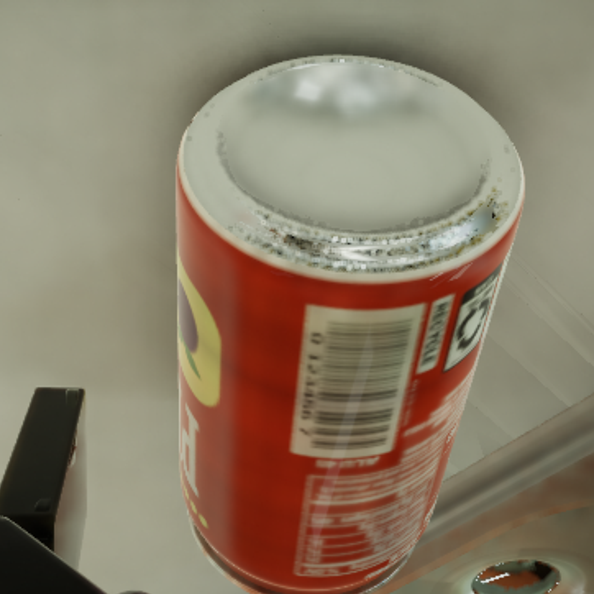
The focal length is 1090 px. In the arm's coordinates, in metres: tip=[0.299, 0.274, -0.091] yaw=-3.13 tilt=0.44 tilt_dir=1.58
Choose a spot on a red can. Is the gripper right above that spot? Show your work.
Red can: at (414, 187)
Spot straight below the gripper: (358, 388)
Gap right in the picture ≈ 0.009 m
Gap up in the picture ≈ 0.021 m
Picture right, in the arm's axes = (cos(yaw), sin(yaw)) = (cos(-3.13), sin(-3.13)) = (-1.000, -0.012)
Picture up, in the arm's axes = (-sin(yaw), cos(yaw)) = (0.012, -1.000)
Move = gap right · picture right + gap up · picture up = 0.009 · (-1.000, -0.012) + 0.021 · (0.012, -1.000) = (-0.009, -0.021) m
New position = tip + move = (0.299, 0.274) + (-0.009, -0.021) = (0.290, 0.253) m
Distance to move = √((-0.009)² + (-0.021)²) = 0.023 m
Lined up (within 0.02 m)? 0.023 ≥ 0.02, so no
